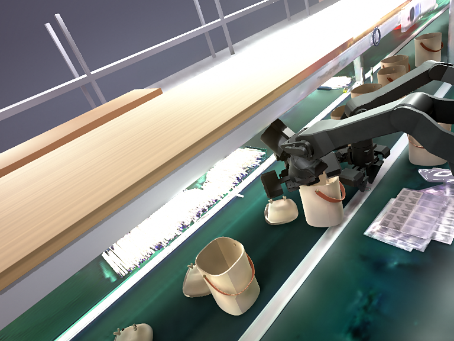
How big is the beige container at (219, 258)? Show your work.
True size ≈ 17.5 cm
Edge pixels: (211, 241), (249, 308)
Size in the image = √((249 - 211)² + (308 - 241)²) = 77 px
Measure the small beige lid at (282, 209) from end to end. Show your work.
True size ≈ 10.1 cm
Edge pixels: (264, 214), (296, 206)
Size in the image = √((296 - 264)² + (214 - 206)²) = 33 px
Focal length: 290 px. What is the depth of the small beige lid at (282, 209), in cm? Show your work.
Distance = focal length · true size / size in the image = 290 · 10.1 / 33 = 88.8 cm
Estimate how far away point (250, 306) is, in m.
0.69
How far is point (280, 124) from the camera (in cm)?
61.7
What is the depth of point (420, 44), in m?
1.51
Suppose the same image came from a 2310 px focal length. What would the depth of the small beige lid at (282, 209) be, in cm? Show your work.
Distance = focal length · true size / size in the image = 2310 · 10.1 / 33 = 707.0 cm
